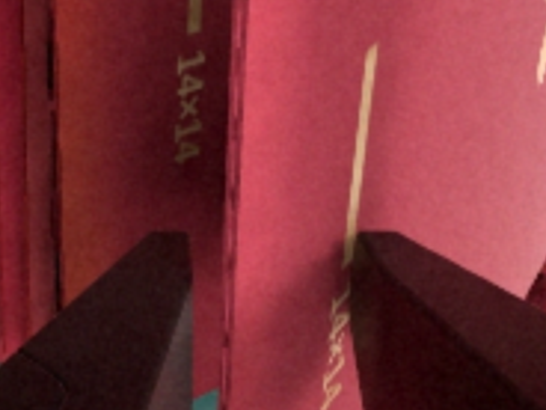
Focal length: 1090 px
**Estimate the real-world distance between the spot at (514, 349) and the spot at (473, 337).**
~3 mm

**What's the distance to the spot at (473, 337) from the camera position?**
~82 mm

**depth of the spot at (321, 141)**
~94 mm

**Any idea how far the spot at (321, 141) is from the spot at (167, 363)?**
~26 mm

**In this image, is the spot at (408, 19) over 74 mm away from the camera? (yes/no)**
Yes

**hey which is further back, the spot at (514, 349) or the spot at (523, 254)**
The spot at (523, 254)

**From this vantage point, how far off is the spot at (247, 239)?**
~89 mm

